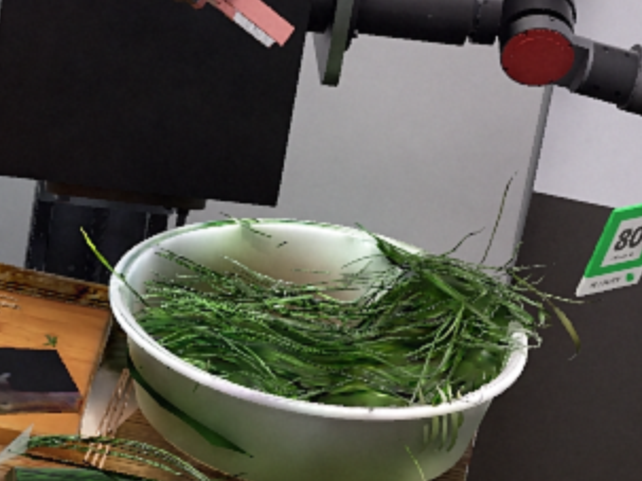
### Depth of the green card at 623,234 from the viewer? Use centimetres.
381 cm.

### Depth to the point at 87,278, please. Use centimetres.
446 cm.

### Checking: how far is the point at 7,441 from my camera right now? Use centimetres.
376 cm.

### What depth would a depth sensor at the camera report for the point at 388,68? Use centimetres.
545 cm.

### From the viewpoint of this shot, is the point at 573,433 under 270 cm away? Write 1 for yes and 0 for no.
0

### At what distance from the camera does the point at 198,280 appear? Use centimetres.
394 cm.

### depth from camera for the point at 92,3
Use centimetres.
405 cm.

